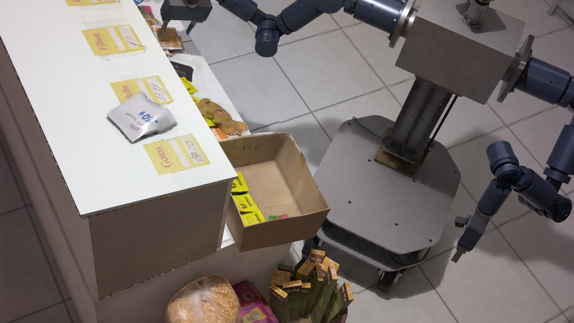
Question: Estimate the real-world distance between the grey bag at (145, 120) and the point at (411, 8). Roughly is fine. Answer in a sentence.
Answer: The straight-line distance between the grey bag at (145, 120) and the point at (411, 8) is 85 centimetres.

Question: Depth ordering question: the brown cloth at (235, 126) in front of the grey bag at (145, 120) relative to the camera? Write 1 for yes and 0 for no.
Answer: 0

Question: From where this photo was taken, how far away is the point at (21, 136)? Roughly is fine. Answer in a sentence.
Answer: The distance from the camera to the point at (21, 136) is 220 centimetres.

